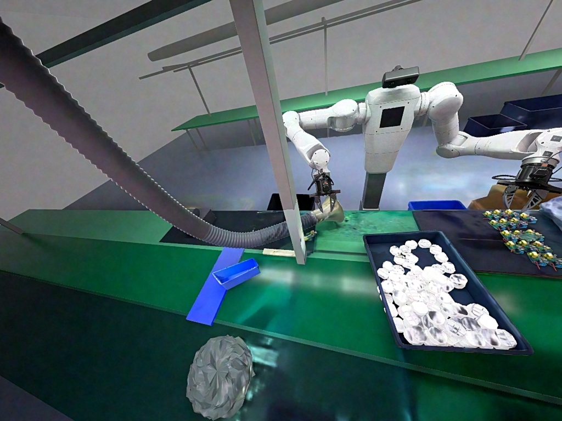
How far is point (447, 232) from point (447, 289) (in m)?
0.351

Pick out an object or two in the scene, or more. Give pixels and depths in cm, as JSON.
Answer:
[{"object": "dark parts tray", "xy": [466, 296], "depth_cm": 66.7}, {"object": "black mat", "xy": [466, 237], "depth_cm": 84.5}]

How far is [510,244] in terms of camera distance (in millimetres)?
768

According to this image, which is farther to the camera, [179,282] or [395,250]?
[179,282]

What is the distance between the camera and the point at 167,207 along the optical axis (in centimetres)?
63.7

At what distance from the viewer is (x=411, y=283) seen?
2.265 ft

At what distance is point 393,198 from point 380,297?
5.865 feet

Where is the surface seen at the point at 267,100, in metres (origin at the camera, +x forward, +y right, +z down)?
(0.410, -0.033, -0.264)

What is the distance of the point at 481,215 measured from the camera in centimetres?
91.3

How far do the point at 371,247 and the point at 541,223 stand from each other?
791 millimetres

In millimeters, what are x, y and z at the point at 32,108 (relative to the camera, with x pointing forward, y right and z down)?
(378, -546, -224)

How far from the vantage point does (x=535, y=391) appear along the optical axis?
0.488 meters

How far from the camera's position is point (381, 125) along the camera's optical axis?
835mm

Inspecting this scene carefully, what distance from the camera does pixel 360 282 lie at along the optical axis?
0.793 m

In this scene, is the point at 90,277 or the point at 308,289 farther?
the point at 90,277

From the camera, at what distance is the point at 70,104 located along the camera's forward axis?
15.87 inches

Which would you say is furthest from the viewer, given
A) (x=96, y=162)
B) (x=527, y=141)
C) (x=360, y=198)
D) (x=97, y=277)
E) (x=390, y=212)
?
(x=360, y=198)

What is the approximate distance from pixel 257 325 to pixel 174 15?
1265 millimetres
